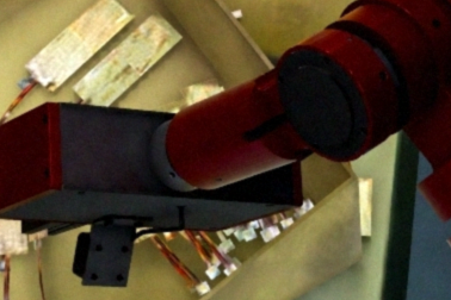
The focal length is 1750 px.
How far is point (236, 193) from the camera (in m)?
0.90
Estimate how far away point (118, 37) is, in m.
1.07
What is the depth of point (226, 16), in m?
1.01
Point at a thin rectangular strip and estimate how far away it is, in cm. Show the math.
Position in the image: (113, 80)
Edge pixels: (111, 51), (137, 79)
Size in the image = √((137 - 111)² + (79 - 51)²) = 38 px
Actual size ≈ 2.3 cm
Depth = focal length · actual size / size in the image = 1750 · 2.3 / 38 = 105.9 cm
